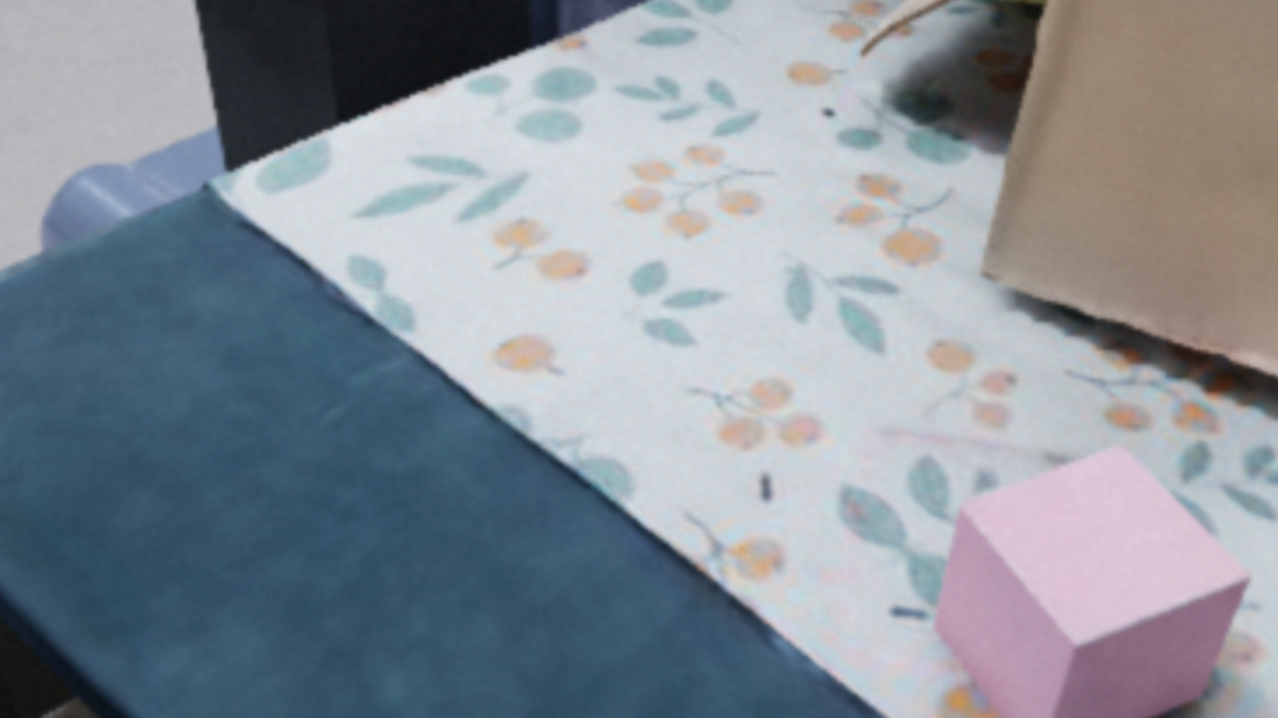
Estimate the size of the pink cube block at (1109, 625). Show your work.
Actual size ≈ 9.6 cm
Opposite edges: (1004, 487), (1171, 706)
Size in pixels = sqrt((1171 - 1004)^2 + (706 - 487)^2) = 275 px
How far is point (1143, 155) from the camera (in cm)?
66.7
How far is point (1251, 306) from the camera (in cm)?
65.7
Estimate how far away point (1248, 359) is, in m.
0.661
